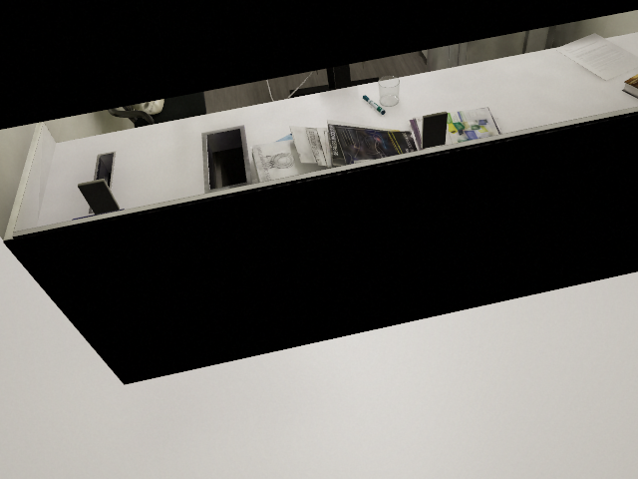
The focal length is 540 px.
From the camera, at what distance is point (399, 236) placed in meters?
1.978

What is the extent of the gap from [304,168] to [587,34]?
220.4 cm

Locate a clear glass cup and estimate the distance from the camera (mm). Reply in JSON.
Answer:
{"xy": [390, 84], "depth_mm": 2085}

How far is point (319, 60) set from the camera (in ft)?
4.607

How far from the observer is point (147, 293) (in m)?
1.970

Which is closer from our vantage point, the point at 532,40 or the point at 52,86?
the point at 52,86

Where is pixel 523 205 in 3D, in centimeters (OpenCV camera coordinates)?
(75.5, -12.7, 197.3)

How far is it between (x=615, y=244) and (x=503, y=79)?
860mm

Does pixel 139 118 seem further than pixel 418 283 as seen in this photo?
Yes

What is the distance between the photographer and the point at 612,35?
2.816 m

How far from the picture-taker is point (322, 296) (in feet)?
7.130

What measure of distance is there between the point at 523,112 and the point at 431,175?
49.8 centimetres

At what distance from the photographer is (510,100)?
79.66 inches

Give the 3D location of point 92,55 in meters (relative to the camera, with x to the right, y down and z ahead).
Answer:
(-0.534, -0.434, 1.297)

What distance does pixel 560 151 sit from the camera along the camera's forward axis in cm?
180.0

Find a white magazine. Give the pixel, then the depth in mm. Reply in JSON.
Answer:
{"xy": [314, 139], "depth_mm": 1856}

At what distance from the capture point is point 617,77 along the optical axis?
2.045 meters

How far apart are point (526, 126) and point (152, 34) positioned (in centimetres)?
130.1

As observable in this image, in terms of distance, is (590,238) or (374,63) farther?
(374,63)
